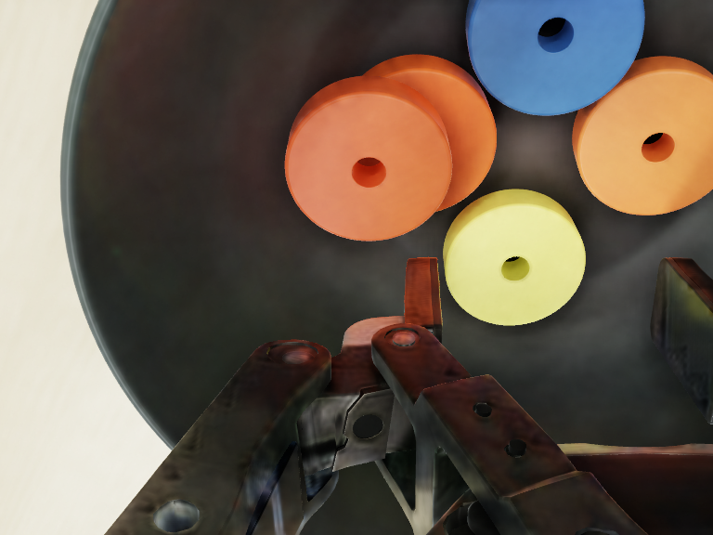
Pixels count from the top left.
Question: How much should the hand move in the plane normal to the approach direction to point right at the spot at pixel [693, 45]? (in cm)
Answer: right 3.1 cm; up 5.7 cm

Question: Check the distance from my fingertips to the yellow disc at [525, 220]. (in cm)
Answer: around 1.8 cm

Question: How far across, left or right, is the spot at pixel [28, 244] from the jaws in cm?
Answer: left 13.7 cm

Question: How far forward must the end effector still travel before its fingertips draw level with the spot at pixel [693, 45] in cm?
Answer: around 0.9 cm

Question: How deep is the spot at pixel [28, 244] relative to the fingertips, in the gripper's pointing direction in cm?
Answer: around 2.3 cm

